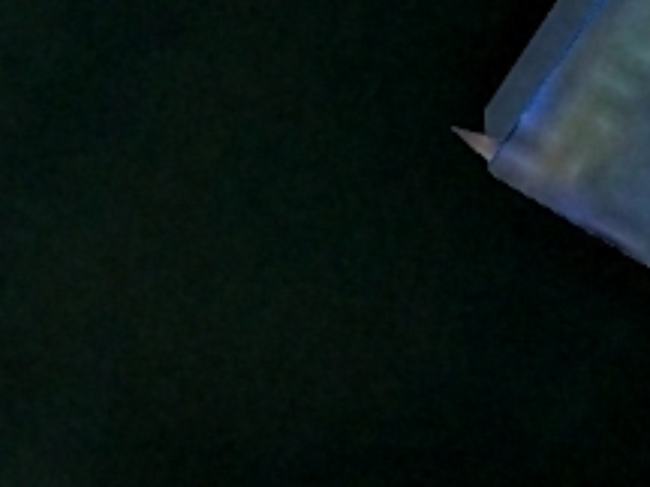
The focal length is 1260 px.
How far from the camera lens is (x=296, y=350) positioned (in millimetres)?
192

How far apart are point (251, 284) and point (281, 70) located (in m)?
0.032

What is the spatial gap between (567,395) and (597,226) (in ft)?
0.153

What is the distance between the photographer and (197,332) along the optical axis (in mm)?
193

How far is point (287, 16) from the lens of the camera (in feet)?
0.575

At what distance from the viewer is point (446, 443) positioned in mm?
195

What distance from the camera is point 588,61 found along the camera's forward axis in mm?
145

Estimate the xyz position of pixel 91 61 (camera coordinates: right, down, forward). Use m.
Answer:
(-0.032, -0.025, 0.180)

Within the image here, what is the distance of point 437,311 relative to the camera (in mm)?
188

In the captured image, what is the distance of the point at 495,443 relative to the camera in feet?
0.638

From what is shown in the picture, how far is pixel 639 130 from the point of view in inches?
5.78

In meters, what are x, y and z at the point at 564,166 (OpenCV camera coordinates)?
(0.028, -0.009, 0.149)

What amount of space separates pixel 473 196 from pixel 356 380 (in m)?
0.034

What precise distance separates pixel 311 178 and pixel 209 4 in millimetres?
28

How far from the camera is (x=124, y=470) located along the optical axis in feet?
0.664

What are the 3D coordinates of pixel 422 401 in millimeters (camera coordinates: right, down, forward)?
(15, 24, 193)
